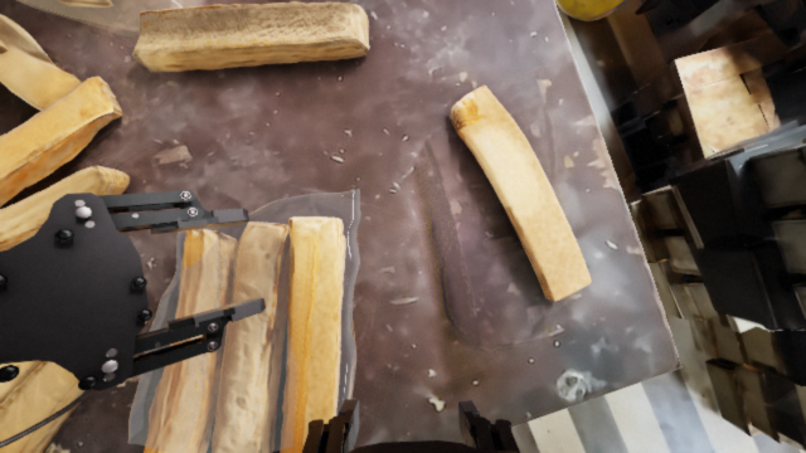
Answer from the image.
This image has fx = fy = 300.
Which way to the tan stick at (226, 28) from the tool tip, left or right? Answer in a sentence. To bring the tool in line with the tan stick at (226, 28), nudge it left.
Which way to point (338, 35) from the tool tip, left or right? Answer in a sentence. To bring the tool in line with point (338, 35), nudge it left.
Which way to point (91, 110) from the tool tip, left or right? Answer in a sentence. To bring the tool in line with point (91, 110), nudge it left.
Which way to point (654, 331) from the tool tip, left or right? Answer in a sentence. To bring the tool in line with point (654, 331), nudge it right.
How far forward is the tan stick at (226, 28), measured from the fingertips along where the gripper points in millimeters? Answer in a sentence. The fingertips would draw even with the tan stick at (226, 28) after a forward move of 18 millimetres.
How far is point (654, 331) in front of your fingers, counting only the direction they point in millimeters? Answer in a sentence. Point (654, 331) lies ahead of the gripper tips, along the gripper axis, by 72 millimetres.
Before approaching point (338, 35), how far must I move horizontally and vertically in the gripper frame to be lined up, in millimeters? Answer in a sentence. To center point (338, 35) on the tool axis, the gripper moves 56 millimetres left and 272 millimetres up.
